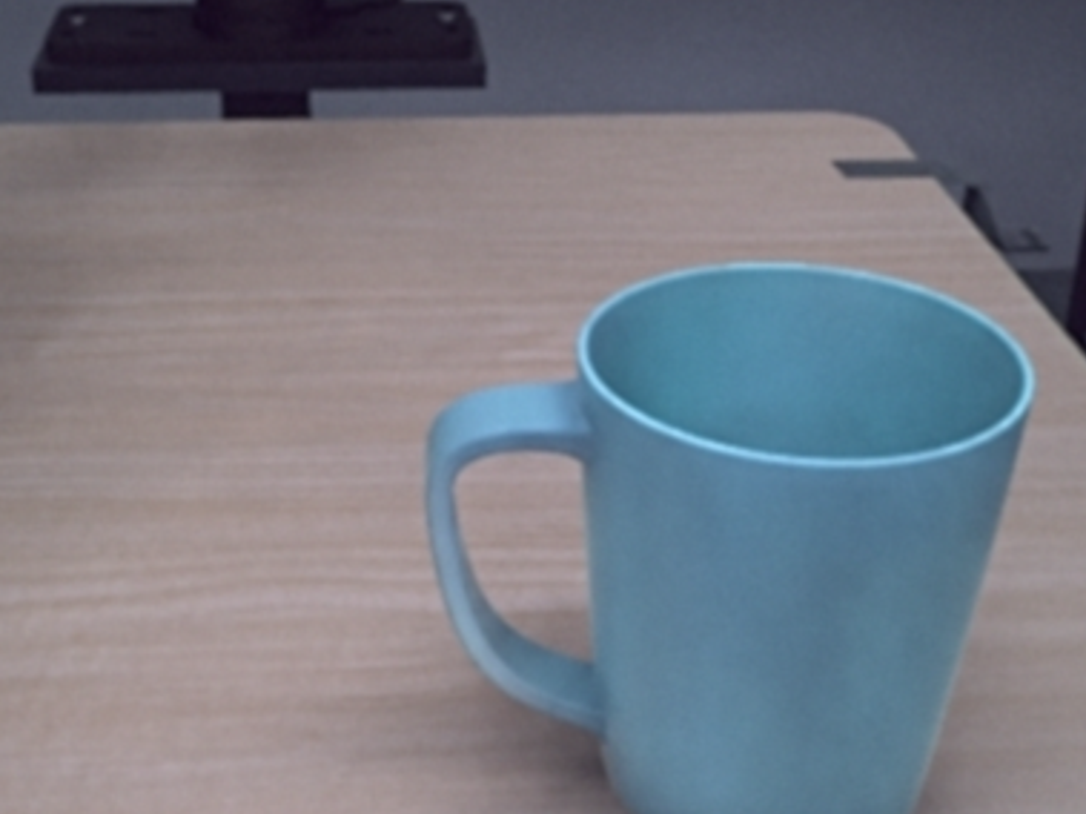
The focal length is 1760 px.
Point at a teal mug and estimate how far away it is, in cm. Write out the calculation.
Position in the image: (800, 580)
Edge pixels: (424, 466), (973, 612)
Apparent size = √((973 - 424)² + (612 - 466)²) = 568 px
True size ≈ 11.0 cm
Distance = focal length · true size / apparent size = 1760 · 11.0 / 568 = 34.1 cm
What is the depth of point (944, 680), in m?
0.351
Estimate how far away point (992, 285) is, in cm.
62.4
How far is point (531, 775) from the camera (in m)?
0.388
